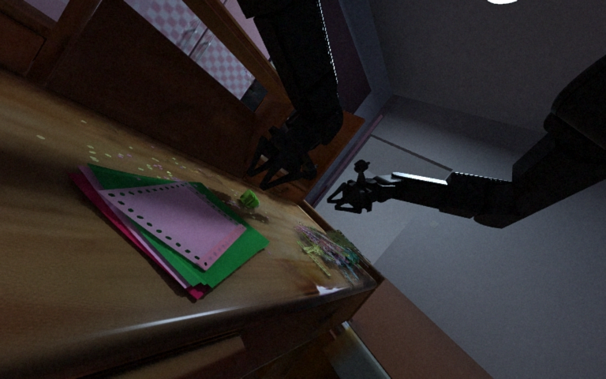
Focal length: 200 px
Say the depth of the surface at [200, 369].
0.132 metres.
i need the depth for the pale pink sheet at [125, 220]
0.164 metres.
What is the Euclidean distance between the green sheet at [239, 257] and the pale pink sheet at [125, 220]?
0.106 metres.
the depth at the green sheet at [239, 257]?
0.218 metres.
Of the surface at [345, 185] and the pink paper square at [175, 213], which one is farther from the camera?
The surface at [345, 185].
